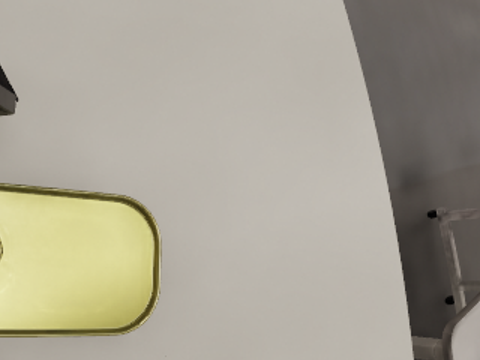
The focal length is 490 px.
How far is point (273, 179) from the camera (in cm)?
31.0
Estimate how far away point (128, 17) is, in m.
0.255
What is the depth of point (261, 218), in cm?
30.4
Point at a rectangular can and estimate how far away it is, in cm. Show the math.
Location: (11, 255)
Edge pixels: (31, 186), (31, 337)
Apparent size = 337 - 186 = 151 px
Physical size ~ 5.7 cm
Distance from the camera = focal length * physical size / apparent size = 490 * 5.7 / 151 = 18.5 cm
